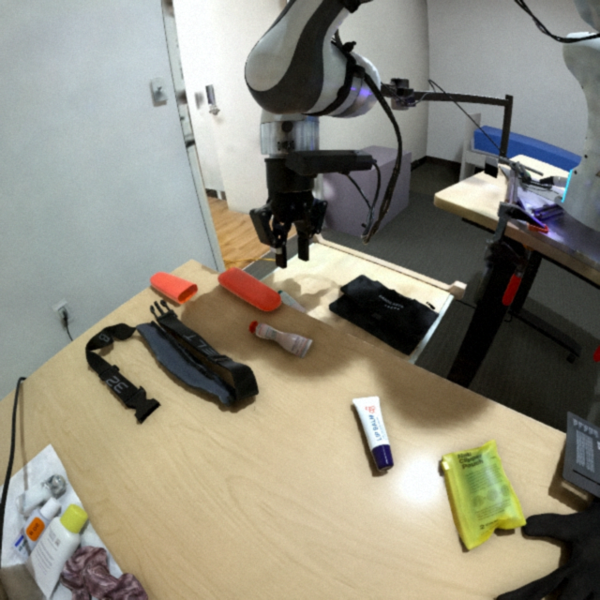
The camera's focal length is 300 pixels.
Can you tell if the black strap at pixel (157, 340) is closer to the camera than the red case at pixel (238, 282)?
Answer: yes
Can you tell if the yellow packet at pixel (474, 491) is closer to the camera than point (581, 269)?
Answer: yes
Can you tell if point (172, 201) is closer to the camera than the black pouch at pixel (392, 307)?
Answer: no
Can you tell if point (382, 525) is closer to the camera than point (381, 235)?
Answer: yes
